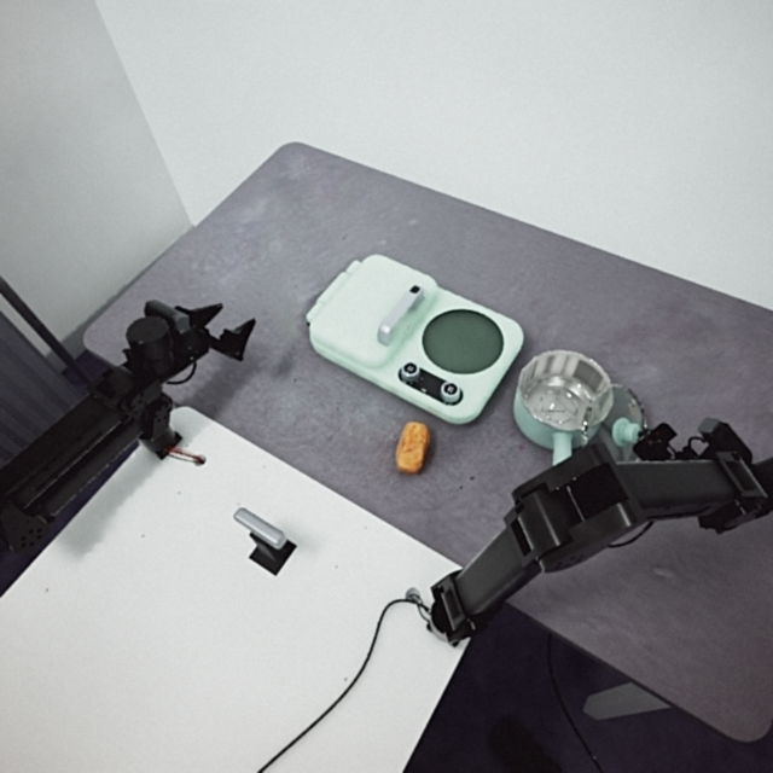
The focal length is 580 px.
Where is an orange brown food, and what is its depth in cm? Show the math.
Location: (411, 446)
Edges: (404, 472), (419, 424)
Size in the image = √((419 - 404)² + (472 - 424)²) = 50 px
Actual size ≈ 8.9 cm
Distance from the camera = focal length · actual size / size in the image = 580 · 8.9 / 50 = 103.2 cm
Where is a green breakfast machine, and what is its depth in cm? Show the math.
Location: (445, 367)
Edges: (326, 290), (499, 381)
Size in the image = √((499 - 326)² + (381 - 290)²) = 195 px
Actual size ≈ 39.1 cm
Distance from the camera = focal length · actual size / size in the image = 580 · 39.1 / 195 = 116.3 cm
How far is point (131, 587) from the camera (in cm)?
95.9
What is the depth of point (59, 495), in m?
0.905
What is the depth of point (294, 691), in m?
0.866
